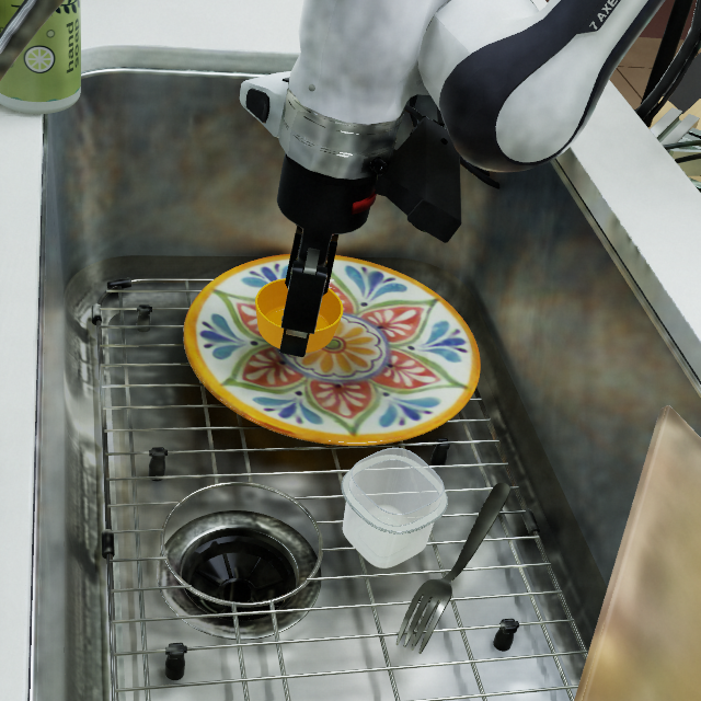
Along the camera's viewing axis, the plastic cup at <377, 510> is 31.0 inches out.
Seen from the camera, the sink grid at <443, 445> lies at a depth of 36.9 inches.
Taking pixel <642, 13> as the reference, pixel <495, 492> is farther away by 6.9 inches.
distance from the fork at <482, 524> to pixel <495, 492> is roughly 1.4 inches
Comparing pixel <214, 137> with the fork at <482, 524>, the object at greater depth is pixel <214, 137>.
Relative to the camera, pixel <148, 515> sits at a depth of 34.1 inches.
The camera sees pixel <58, 115> at a depth of 36.5 inches.
Relative to the camera, pixel <200, 156> sits at a depth of 40.1 inches.
